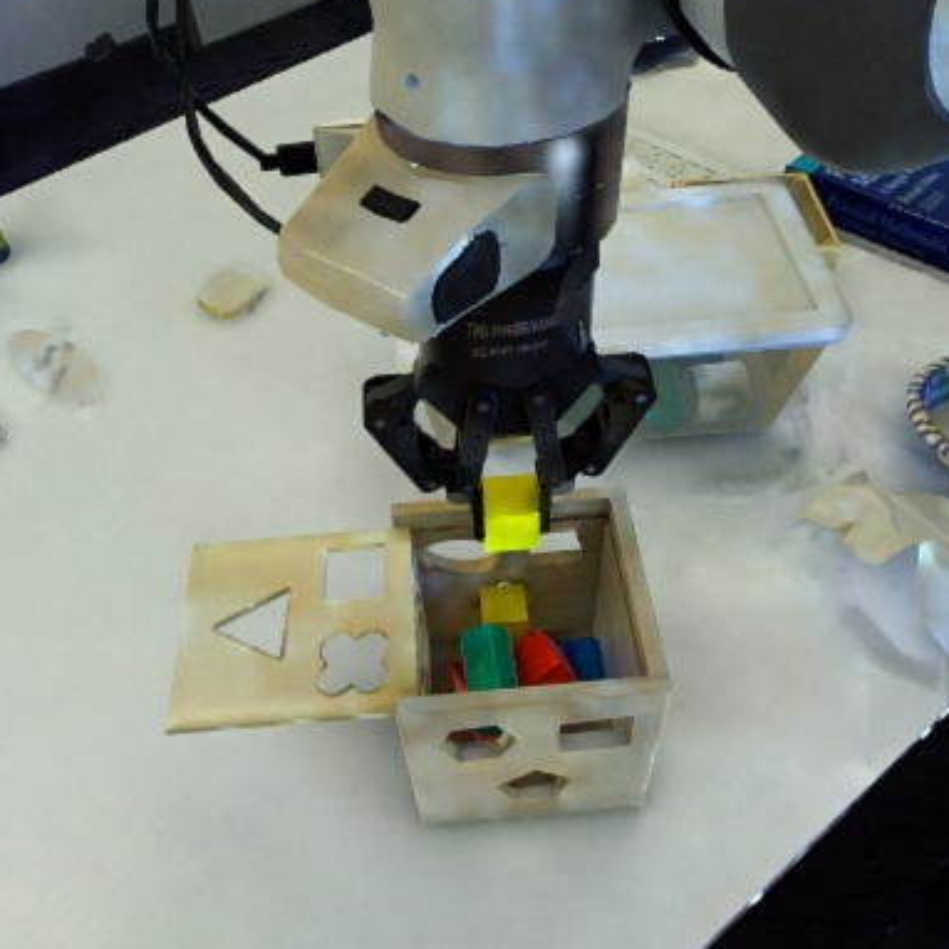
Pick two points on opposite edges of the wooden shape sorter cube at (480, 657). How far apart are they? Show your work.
Actual span ≈ 25.9 cm
Opposite edges: (171, 682), (661, 643)
Span in pixels = sqrt((661 - 171)^2 + (682 - 643)^2) = 492 px
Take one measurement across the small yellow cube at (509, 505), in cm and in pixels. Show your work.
Actual span ≈ 4.1 cm
Opposite edges: (507, 475), (513, 549)
Span in pixels = sqrt((513 - 507)^2 + (549 - 475)^2) = 74 px
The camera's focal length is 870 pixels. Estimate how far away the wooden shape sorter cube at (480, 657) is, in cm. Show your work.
Depth = focal length * actual span / span in pixels = 870 * 25.9 / 492 = 45.8 cm
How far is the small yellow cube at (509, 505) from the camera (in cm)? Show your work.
Depth = focal length * actual span / span in pixels = 870 * 4.1 / 74 = 48.2 cm
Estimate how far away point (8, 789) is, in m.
0.575
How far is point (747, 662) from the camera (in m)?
0.602
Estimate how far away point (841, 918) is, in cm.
120.8
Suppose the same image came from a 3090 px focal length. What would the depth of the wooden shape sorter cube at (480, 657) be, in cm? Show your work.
Depth = focal length * actual span / span in pixels = 3090 * 25.9 / 492 = 162.7 cm
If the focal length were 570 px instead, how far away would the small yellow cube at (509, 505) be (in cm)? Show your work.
Depth = focal length * actual span / span in pixels = 570 * 4.1 / 74 = 31.6 cm
